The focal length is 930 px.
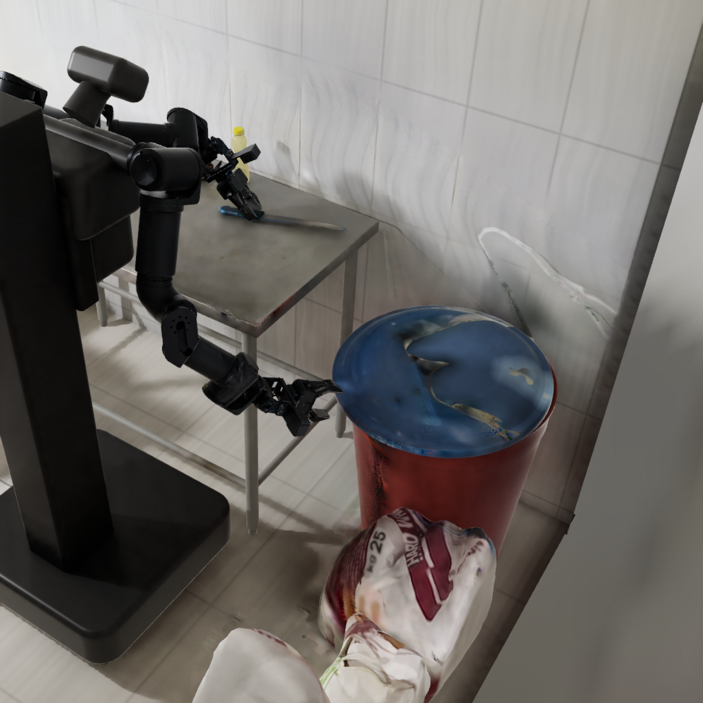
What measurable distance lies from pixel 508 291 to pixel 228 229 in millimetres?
799

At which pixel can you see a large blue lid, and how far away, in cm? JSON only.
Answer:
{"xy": [491, 396], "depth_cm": 232.8}

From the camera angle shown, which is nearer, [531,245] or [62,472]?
[62,472]

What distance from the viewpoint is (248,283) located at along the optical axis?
94.62 inches

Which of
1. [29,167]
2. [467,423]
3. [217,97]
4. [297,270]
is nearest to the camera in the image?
[29,167]

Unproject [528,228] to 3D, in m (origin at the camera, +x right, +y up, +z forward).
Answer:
(0.466, 0.325, 2.459)

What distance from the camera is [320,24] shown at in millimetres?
2461

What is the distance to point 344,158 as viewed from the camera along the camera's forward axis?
2.66 metres

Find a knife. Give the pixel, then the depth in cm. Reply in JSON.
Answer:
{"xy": [317, 224], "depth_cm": 260.2}

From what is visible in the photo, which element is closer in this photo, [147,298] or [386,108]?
[147,298]

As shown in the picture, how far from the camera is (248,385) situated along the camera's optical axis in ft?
7.14

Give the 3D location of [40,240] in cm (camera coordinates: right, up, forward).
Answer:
(-63.4, 22.6, 190.5)

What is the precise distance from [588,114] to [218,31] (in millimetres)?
1096

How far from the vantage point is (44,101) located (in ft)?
7.01

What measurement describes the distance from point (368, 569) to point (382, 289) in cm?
89.3

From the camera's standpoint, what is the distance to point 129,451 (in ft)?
9.23

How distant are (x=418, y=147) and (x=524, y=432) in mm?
813

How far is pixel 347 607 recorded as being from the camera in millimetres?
2387

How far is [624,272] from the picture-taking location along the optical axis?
2.38m
